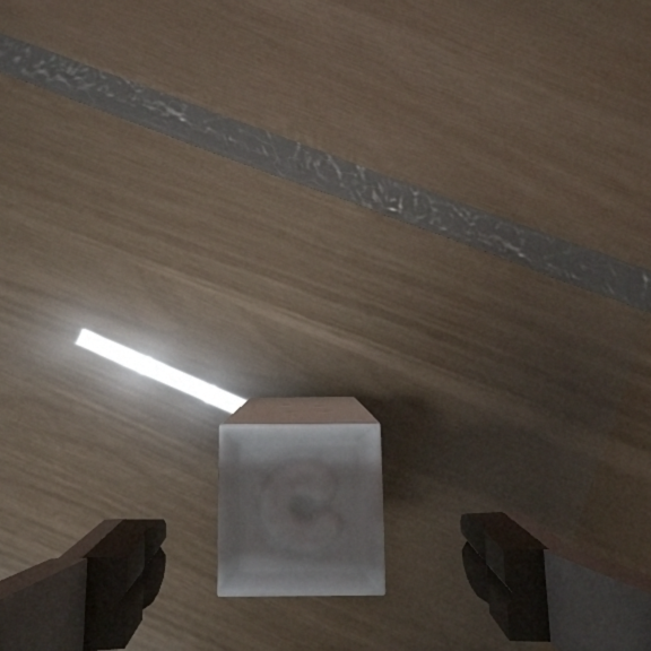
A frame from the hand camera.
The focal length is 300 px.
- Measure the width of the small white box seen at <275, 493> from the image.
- I'd estimate 5.0 centimeters.
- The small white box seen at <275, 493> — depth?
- It's roughly 9.0 centimeters from the lens.
